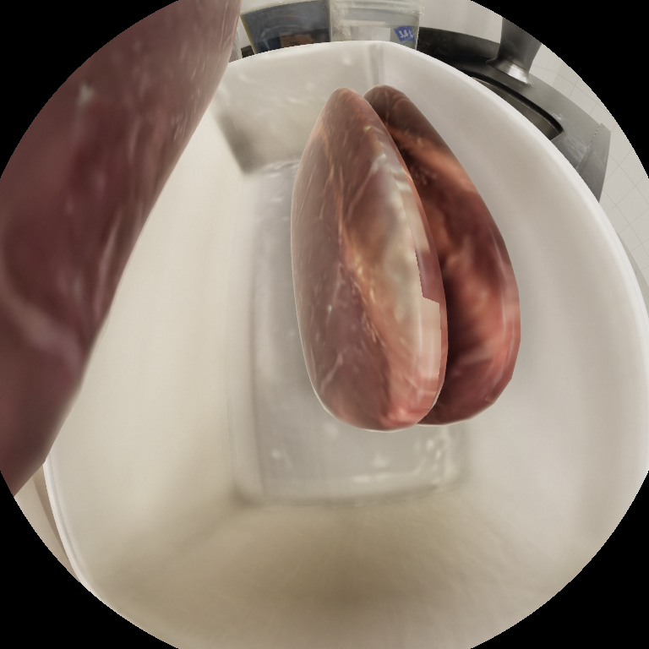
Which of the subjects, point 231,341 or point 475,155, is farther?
point 231,341

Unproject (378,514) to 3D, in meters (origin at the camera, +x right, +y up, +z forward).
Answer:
(0.029, -0.102, 0.102)

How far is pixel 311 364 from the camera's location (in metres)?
0.12

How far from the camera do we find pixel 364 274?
0.08 meters

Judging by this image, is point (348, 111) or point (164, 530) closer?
point (164, 530)

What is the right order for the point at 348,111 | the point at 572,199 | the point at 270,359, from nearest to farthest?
1. the point at 572,199
2. the point at 348,111
3. the point at 270,359

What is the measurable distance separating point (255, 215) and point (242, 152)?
84 millimetres

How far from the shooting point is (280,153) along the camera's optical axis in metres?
0.21

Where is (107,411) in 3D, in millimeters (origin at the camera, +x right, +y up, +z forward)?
(-80, -32, 61)

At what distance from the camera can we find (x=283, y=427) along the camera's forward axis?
0.455 ft

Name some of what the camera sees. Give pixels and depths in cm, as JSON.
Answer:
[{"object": "raw steak", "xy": [341, 214], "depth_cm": 9.4}]

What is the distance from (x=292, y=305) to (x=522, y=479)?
0.523 feet

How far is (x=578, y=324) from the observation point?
0.04 metres

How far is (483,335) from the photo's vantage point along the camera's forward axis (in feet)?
0.21

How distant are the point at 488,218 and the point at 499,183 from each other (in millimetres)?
17

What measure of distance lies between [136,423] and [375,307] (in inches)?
4.08

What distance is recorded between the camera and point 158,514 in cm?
6.6

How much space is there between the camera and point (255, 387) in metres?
0.15
